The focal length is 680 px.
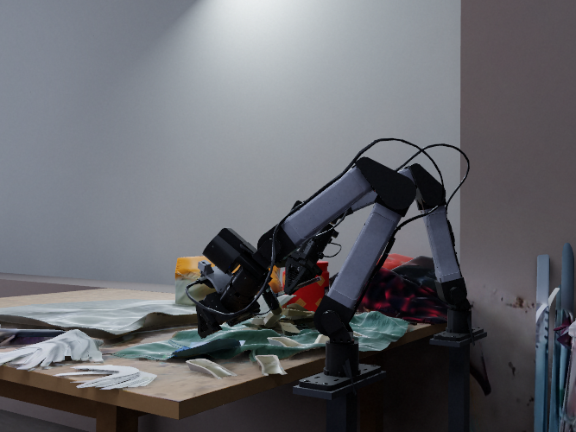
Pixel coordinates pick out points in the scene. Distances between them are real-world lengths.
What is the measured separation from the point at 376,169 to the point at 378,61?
1.724 meters

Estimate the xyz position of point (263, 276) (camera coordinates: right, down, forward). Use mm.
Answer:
(-45, 114, 1285)

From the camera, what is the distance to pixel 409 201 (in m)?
1.218

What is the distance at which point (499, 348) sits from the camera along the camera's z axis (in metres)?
2.236

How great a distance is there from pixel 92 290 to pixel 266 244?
6.870ft

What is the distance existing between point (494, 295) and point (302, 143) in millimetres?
1171

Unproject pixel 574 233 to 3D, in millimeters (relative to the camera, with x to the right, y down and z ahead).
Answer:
(899, 56, 2107)

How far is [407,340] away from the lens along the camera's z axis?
1.955 metres

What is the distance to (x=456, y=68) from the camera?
2648 millimetres

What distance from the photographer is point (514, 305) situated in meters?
2.211

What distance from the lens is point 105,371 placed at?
140.0 centimetres

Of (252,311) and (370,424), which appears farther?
(370,424)

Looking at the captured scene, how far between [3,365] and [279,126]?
188.0 cm

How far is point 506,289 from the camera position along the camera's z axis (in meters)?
2.226

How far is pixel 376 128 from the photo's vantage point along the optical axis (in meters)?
2.841

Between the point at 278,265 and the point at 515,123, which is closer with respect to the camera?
the point at 278,265

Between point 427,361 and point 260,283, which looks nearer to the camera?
point 260,283

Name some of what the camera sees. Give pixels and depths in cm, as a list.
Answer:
- grey wrinkled sheet (118, 318): 212.9 cm
